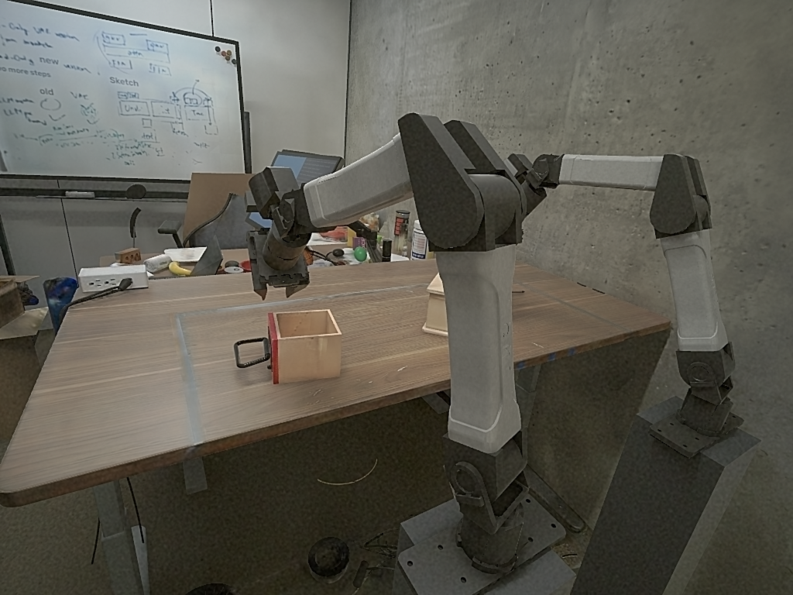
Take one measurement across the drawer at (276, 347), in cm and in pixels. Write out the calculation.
True size ≈ 19.8 cm
Endpoints: (233, 350), (341, 344)
Apparent size = √((341 − 233)² + (350 − 344)²) = 108 px
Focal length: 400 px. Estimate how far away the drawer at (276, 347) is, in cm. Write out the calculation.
Depth = focal length × true size ÷ apparent size = 400 × 19.8 ÷ 108 = 73.3 cm
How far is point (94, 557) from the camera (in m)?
1.257
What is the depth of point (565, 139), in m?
1.438
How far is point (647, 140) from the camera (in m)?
1.203
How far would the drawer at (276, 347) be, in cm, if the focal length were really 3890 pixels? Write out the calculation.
Depth = focal length × true size ÷ apparent size = 3890 × 19.8 ÷ 108 = 713.2 cm
